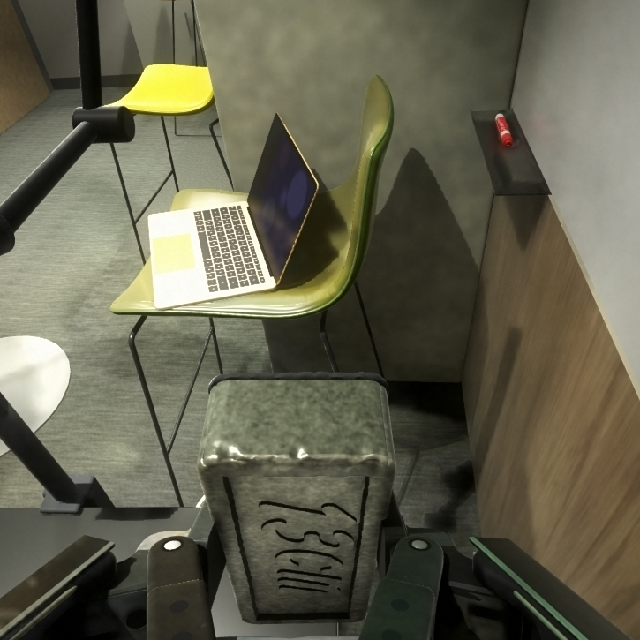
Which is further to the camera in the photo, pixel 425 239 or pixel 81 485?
pixel 425 239

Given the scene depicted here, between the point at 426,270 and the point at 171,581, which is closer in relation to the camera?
the point at 171,581

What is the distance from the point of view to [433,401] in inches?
64.02

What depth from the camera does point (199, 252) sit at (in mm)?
990

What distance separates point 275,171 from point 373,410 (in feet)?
2.980

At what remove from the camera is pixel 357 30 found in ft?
3.236

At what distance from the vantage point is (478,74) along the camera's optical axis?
3.345 ft

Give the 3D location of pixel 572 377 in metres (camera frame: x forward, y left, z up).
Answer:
(0.698, -0.347, -0.079)

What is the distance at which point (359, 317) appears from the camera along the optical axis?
1.505 meters

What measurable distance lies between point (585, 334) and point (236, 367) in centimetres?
131.7

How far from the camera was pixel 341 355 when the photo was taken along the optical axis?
1.627 meters

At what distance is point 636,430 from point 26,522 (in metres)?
0.559

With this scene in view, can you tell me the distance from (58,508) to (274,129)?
2.719 ft

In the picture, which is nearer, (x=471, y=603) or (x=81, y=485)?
(x=471, y=603)

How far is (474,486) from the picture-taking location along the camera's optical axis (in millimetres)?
1404

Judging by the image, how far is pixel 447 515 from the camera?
1.350 meters

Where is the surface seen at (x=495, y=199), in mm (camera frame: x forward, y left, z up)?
(1189, -411, 283)
